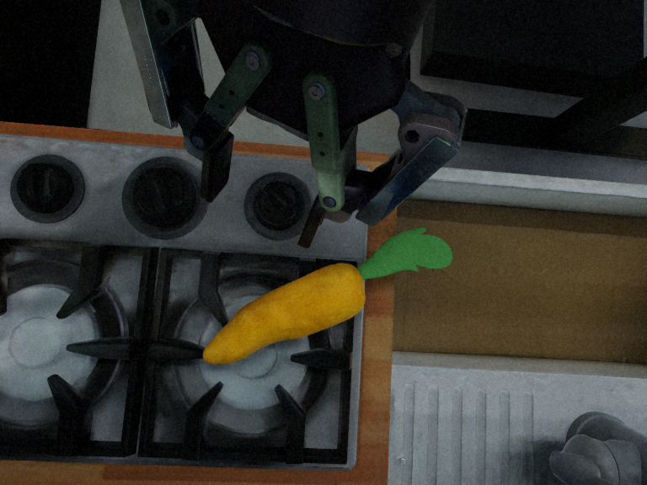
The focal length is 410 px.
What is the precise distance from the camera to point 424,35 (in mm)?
946

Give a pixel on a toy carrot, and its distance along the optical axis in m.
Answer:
(276, 322), 0.240 m

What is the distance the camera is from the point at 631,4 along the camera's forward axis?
905 mm

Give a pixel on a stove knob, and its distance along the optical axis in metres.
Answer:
(283, 207), 0.275 metres

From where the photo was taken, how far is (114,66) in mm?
901

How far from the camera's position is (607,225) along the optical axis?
417 mm

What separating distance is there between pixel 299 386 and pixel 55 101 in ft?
2.60

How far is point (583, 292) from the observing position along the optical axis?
0.42 metres

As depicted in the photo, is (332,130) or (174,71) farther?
(174,71)

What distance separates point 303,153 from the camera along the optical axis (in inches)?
12.53

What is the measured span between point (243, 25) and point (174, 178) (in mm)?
153

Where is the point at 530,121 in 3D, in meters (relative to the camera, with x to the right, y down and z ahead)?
(0.470, -0.275, 0.928)

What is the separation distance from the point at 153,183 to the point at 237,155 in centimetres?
6.5

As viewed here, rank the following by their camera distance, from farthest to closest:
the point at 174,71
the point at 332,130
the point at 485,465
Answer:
the point at 485,465
the point at 174,71
the point at 332,130

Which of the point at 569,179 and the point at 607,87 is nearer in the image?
the point at 569,179

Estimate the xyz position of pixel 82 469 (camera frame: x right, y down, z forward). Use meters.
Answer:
(-0.165, 0.155, 0.280)

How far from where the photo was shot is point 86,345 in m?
0.26

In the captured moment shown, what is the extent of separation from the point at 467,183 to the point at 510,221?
0.10 m

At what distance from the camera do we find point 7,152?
28.7cm

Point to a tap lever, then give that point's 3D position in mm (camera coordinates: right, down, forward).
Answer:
[587, 461], at (160, 133, 248)
